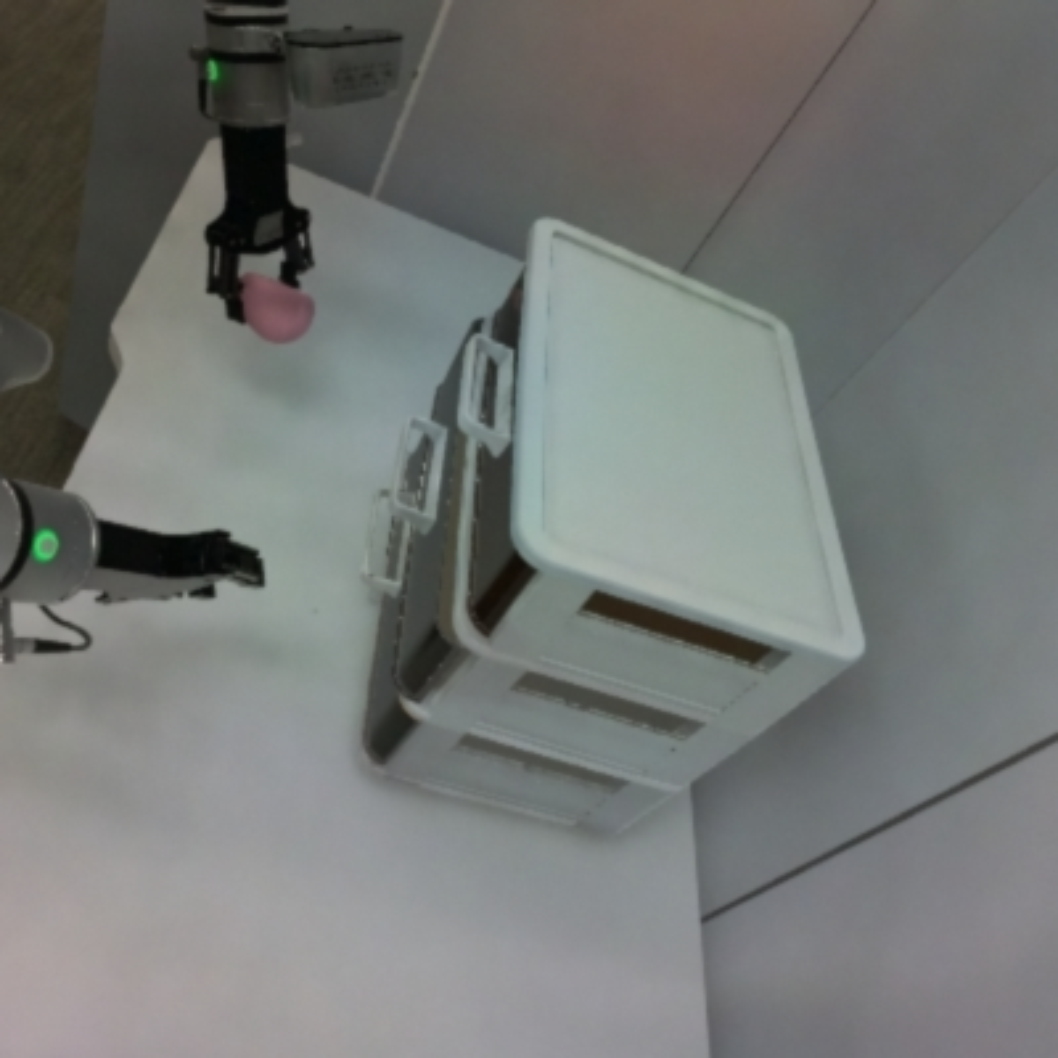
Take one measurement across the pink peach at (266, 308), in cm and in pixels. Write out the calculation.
Physical size ≈ 5.7 cm
Edge pixels: (240, 297), (308, 326)
Apparent size = √((308 - 240)² + (326 - 297)²) = 74 px
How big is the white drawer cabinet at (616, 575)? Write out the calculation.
Physical size ≈ 44.3 cm
Edge pixels: (516, 811), (736, 299)
Apparent size = √((736 - 516)² + (811 - 299)²) = 557 px
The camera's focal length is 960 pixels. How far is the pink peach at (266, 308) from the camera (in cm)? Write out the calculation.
Distance = focal length × physical size / apparent size = 960 × 5.7 / 74 = 73.9 cm
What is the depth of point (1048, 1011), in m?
0.489
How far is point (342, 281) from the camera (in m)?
1.074
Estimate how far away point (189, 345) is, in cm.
92.4
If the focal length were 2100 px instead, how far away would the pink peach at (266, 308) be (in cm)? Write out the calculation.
Distance = focal length × physical size / apparent size = 2100 × 5.7 / 74 = 161.8 cm
